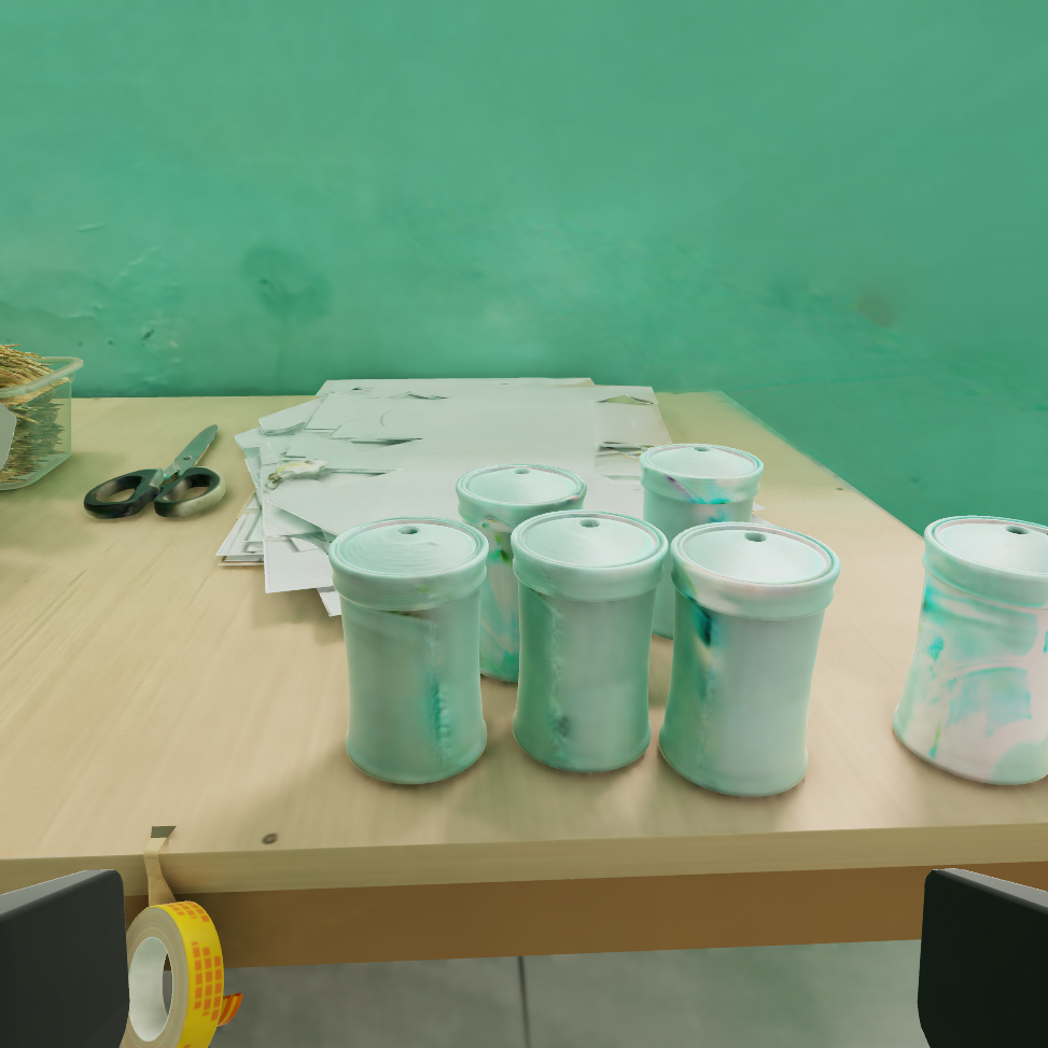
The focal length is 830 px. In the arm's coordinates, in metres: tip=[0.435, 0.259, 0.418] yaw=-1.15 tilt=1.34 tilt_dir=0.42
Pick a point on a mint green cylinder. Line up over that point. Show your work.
Mint green cylinder: at (413, 724)
Spot straight below the gripper: below the image
Offset right in the image ≈ -0.030 m
Offset up in the image ≈ 0.172 m
Image right, in the arm's axes = (cos(yaw), sin(yaw)) = (cos(-1.15), sin(-1.15)) = (0.408, -0.913)
Image up, in the arm's axes = (-sin(yaw), cos(yaw)) = (0.913, 0.408)
Move = offset right * image right + offset up * image up = -0.030 * (0.408, -0.913) + 0.172 * (0.913, 0.408) = (0.145, 0.098) m
Goal = tip + move = (0.435, 0.259) + (0.145, 0.098) = (0.580, 0.357) m
Distance to move = sqrt(0.145^2 + 0.098^2) = 0.175 m
Lined up already (within 0.02 m)? 0.175 >= 0.02, so no
